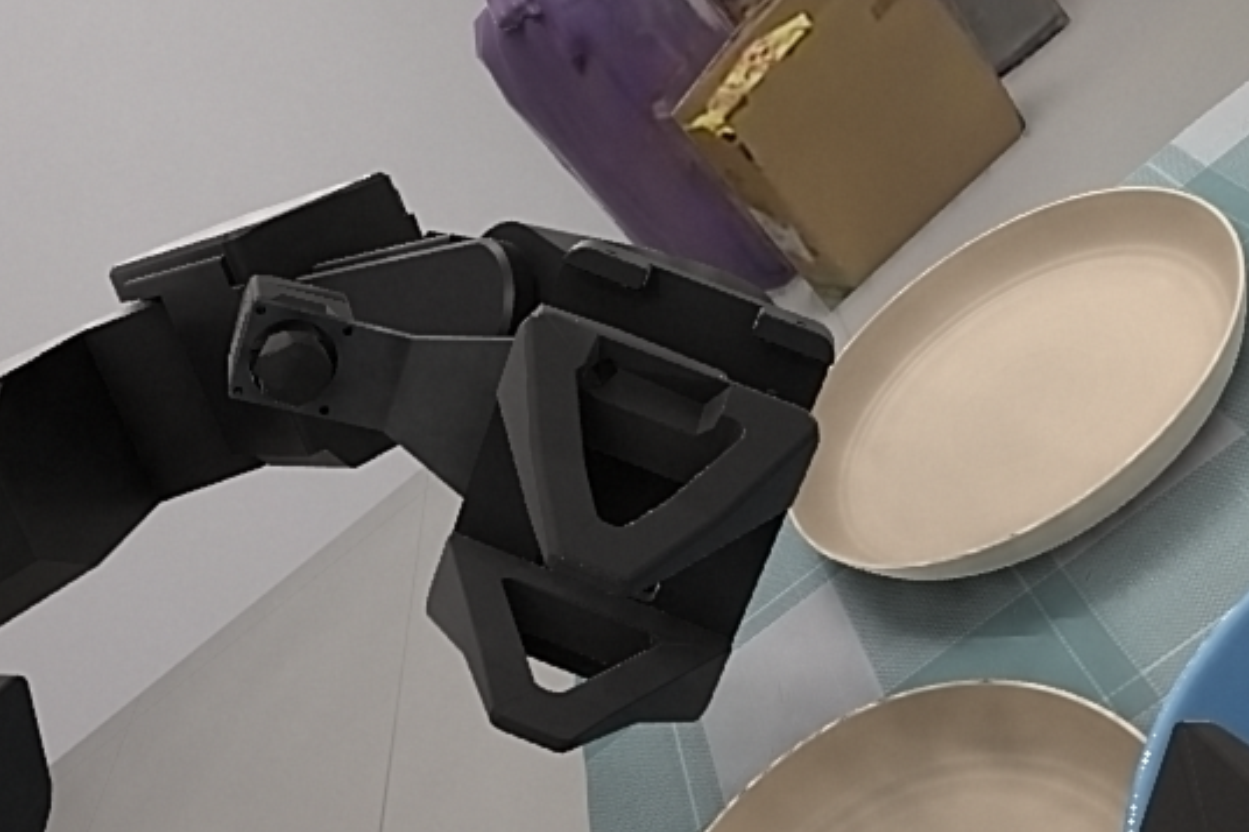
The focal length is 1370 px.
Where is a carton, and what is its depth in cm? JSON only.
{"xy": [823, 75], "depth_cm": 164.6}
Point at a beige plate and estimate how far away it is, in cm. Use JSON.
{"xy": [1084, 371], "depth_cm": 53.9}
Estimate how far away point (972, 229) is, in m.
1.625
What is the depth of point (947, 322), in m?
0.626
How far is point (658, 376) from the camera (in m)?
0.290
